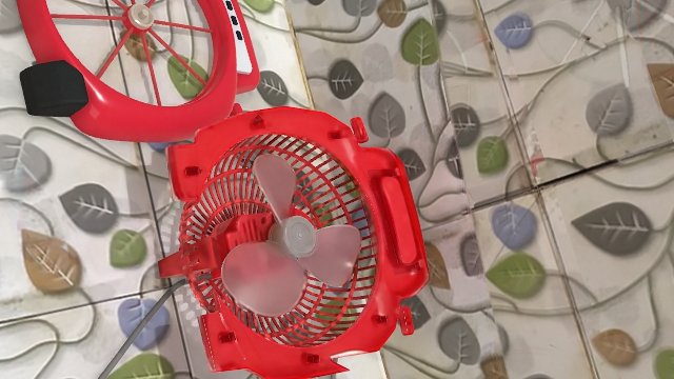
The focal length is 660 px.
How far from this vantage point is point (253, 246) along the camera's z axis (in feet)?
1.950

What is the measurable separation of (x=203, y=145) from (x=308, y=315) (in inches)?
8.30

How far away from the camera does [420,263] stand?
70.6 cm

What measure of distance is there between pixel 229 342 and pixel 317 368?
91 millimetres

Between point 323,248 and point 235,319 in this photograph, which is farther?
point 323,248

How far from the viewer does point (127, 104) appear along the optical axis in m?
0.597

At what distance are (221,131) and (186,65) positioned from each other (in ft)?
0.412

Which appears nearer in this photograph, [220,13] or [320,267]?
[320,267]

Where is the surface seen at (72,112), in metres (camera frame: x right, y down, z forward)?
(-0.231, -0.068, 0.580)

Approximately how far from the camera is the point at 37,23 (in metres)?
0.570

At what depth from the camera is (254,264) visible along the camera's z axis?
0.591 m

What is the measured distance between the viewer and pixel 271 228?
630 mm

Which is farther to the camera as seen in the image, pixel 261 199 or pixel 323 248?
pixel 261 199

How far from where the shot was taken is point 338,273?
0.647 meters

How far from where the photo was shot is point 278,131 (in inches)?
25.05

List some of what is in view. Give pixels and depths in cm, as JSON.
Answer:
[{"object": "gray cable", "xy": [104, 376], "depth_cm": 54.1}, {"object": "red spoked ring", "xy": [106, 111], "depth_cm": 58.6}]

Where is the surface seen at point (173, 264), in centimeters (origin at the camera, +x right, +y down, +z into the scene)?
(-14.7, 6.7, 59.4)

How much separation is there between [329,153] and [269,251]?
0.415 feet
